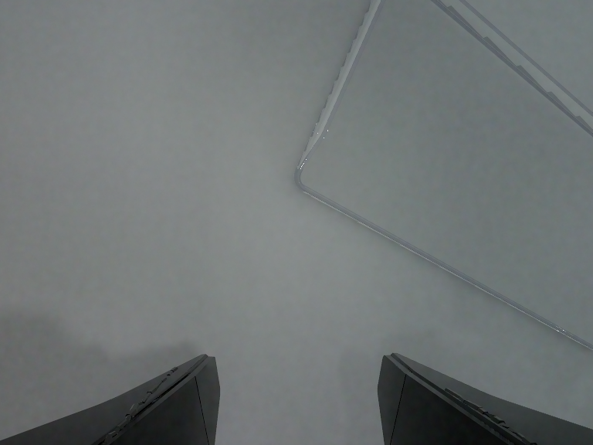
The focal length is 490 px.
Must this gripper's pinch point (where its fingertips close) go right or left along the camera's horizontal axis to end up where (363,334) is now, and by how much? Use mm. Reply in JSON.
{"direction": "right", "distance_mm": 28}

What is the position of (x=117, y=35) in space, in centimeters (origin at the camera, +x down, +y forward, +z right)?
(-6.2, 16.5, -6.0)

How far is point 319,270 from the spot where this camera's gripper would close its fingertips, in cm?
10.8

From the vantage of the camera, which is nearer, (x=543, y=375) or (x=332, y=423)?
(x=332, y=423)

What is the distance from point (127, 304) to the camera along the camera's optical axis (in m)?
0.170

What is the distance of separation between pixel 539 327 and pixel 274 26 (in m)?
0.199

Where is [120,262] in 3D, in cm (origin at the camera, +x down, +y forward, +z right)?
(1.4, 16.9, -6.0)

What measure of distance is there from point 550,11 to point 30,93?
0.241m

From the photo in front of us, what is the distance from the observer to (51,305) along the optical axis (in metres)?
0.160

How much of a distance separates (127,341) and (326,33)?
0.455 feet

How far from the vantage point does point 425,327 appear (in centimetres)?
22.5

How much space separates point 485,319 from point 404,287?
0.052 m

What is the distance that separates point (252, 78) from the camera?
0.185 meters

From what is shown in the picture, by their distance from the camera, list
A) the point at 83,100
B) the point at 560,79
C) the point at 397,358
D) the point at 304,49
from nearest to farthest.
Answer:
the point at 397,358 < the point at 83,100 < the point at 304,49 < the point at 560,79

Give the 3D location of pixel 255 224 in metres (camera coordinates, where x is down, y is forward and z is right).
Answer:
(0.001, 0.189, -0.015)

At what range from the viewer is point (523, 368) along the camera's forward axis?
253mm

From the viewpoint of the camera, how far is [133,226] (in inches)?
6.69

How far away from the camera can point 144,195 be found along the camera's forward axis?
0.171 metres

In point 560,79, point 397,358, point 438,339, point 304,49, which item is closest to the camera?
point 397,358

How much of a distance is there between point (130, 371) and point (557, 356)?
21.8 cm

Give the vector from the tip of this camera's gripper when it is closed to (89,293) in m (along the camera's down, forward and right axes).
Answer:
(0.000, 0.071, -0.070)

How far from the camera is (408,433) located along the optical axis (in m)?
0.075

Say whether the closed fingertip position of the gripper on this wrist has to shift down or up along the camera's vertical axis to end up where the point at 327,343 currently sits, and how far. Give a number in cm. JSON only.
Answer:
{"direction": "down", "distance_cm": 2.6}

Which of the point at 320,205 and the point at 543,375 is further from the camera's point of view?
the point at 543,375

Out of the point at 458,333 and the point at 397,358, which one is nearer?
the point at 397,358

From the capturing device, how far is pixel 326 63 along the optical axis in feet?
0.649

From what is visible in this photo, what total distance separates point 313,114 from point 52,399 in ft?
0.452
